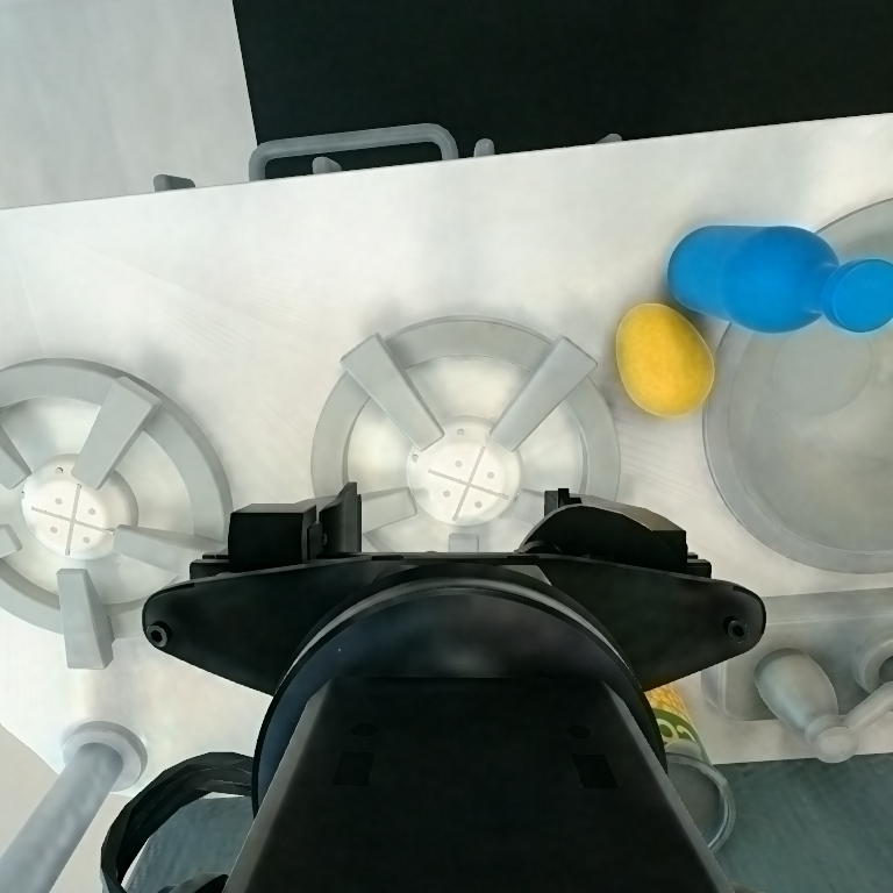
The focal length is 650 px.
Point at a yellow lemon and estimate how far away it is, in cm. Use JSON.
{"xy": [678, 371], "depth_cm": 23.2}
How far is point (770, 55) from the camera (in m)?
0.655
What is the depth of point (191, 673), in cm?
31.7
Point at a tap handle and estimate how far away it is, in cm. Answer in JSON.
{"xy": [815, 705], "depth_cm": 26.4}
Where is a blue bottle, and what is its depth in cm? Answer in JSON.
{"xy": [763, 269], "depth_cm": 18.4}
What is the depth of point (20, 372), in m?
0.261
